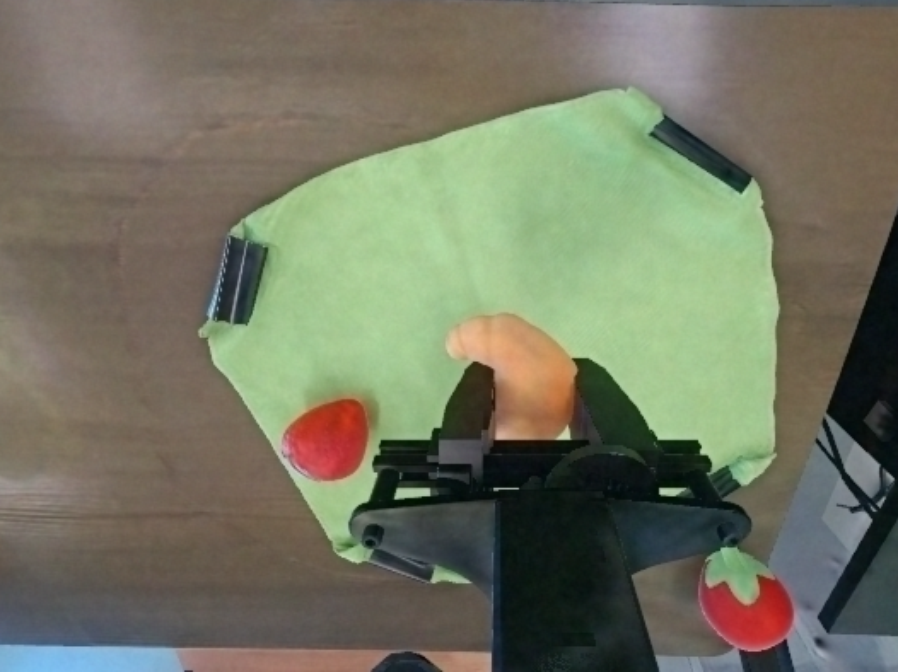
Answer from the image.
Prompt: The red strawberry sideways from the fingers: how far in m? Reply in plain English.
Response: I'd say 0.109 m to the left.

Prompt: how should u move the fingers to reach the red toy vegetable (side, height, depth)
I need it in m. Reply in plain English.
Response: Move 0.145 m to the right, 0.167 m down and 0.022 m forward.

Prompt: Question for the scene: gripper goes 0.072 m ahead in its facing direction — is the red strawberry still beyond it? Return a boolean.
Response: false

